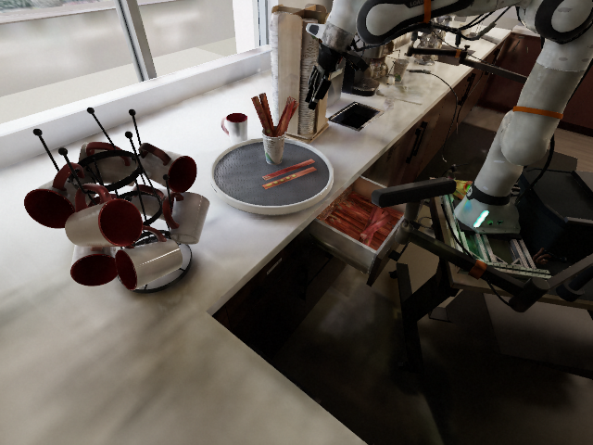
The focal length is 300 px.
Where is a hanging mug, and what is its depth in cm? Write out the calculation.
Location: (176, 169)
Edge pixels: (160, 184), (171, 151)
Apparent size = √((171 − 160)² + (184 − 151)²) = 35 px
True size ≈ 7.8 cm
Distance from the camera = focal length × true size / apparent size = 300 × 7.8 / 35 = 66.9 cm
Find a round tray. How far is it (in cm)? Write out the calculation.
Location: (241, 163)
Edge pixels: (209, 176), (333, 176)
Apparent size = 333 − 209 = 124 px
True size ≈ 44.6 cm
Distance from the camera = focal length × true size / apparent size = 300 × 44.6 / 124 = 107.9 cm
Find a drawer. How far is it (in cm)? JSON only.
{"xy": [347, 244], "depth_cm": 102.9}
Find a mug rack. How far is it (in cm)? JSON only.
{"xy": [127, 180], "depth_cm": 58.3}
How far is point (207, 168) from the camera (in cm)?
115.6
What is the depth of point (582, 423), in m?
1.35
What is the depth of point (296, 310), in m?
1.36
